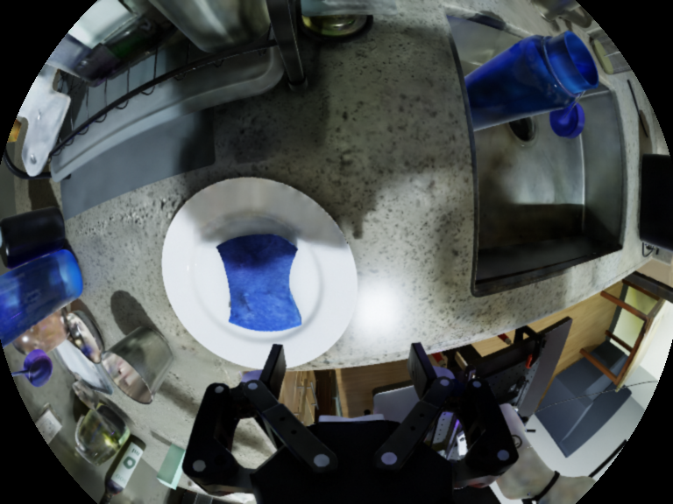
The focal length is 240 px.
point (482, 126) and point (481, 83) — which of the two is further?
point (482, 126)

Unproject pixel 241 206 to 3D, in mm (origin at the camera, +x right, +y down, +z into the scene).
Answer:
(-92, -45, 217)

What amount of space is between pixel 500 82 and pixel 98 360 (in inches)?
30.61

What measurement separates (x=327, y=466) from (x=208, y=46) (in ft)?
0.865

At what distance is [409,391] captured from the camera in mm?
417

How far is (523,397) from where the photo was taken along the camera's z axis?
459 mm

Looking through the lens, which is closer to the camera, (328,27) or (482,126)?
(328,27)

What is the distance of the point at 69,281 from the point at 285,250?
0.383 metres

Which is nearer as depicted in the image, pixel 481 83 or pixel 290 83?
pixel 290 83

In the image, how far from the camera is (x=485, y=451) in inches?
2.46

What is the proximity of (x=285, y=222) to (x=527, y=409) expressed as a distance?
3.128ft

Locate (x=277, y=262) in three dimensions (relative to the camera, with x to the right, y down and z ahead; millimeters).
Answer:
(-56, 9, 221)

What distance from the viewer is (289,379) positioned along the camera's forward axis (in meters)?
0.682

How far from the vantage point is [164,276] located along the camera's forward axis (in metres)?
0.225

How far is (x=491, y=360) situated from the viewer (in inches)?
16.31

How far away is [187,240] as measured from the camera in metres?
0.222

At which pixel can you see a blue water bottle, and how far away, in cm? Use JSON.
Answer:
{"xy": [512, 74], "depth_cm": 16.1}

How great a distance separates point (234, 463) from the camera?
0.062 metres

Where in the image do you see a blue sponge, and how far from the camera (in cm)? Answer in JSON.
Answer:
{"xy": [250, 274], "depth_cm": 22.4}
